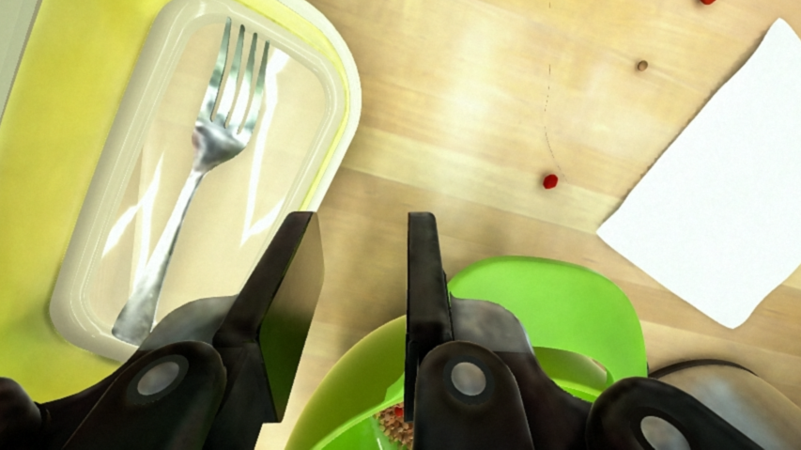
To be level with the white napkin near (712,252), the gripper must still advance 10.7 cm.
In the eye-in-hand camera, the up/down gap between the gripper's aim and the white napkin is 8.1 cm down.
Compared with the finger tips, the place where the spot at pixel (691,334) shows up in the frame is lower.
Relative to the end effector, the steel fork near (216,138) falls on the left.
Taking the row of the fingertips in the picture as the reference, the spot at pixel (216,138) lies above it.
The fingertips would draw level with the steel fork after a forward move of 9.2 cm.
